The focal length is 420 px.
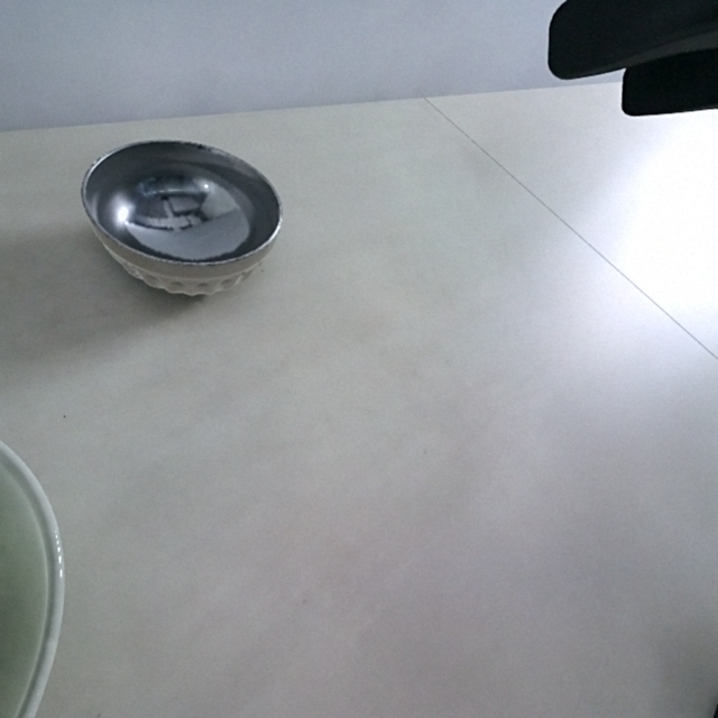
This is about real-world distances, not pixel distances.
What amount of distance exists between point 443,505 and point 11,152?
0.473 metres

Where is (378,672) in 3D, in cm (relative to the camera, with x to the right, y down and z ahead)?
(1.1, 18.1, 24.2)

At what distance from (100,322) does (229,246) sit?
0.397 ft

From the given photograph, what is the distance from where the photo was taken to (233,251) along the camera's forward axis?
366 mm

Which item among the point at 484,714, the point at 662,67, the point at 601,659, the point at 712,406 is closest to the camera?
the point at 662,67

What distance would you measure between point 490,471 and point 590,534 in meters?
0.092

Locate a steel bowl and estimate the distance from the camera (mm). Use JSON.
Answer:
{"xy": [199, 240], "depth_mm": 368}

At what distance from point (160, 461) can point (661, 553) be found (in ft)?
1.288

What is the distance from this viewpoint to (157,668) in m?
0.215

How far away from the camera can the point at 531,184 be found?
0.634 m

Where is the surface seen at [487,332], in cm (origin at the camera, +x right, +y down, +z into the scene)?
(13.0, -2.7, 42.6)

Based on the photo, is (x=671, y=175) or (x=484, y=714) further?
(x=671, y=175)

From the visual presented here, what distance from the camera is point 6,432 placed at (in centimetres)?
25.2

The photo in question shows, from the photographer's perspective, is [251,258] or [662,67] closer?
[662,67]

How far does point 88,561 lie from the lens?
0.230 meters

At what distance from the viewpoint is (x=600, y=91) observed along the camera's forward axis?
3.314 ft

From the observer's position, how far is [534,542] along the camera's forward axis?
1.034 feet

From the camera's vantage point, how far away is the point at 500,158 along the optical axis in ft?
2.137
